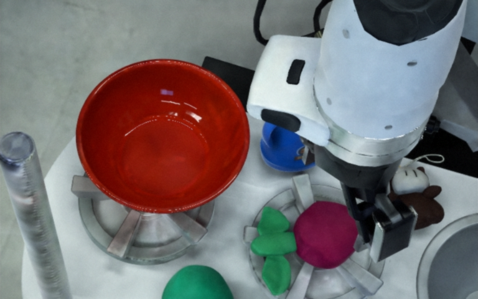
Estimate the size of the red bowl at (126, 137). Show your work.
True span ≈ 16.0 cm
Edges: (75, 136), (250, 136)
Apparent span = 250 - 75 = 175 px
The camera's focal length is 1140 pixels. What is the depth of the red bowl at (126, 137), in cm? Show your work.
Depth = focal length * true span / apparent span = 1140 * 16.0 / 175 = 104.2 cm
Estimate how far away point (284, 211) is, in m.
1.099
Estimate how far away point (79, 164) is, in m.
1.112
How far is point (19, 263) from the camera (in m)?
1.523
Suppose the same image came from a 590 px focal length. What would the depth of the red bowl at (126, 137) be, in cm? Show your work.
Depth = focal length * true span / apparent span = 590 * 16.0 / 175 = 53.9 cm
